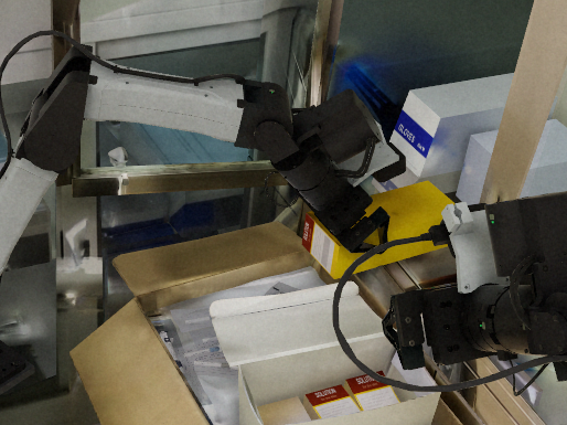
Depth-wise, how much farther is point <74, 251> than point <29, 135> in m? 0.66m
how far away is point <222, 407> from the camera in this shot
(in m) 1.39m
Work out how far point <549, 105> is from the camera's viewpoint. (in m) 1.12m
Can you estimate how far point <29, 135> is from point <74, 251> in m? 0.68m
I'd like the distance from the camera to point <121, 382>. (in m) 1.43m
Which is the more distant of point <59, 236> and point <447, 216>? Point <59, 236>
